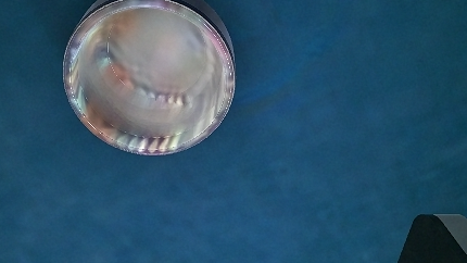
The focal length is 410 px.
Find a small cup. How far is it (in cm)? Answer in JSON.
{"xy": [164, 60], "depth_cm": 17.5}
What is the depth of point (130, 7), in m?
0.132
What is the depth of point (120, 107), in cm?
17.6
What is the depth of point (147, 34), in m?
0.169
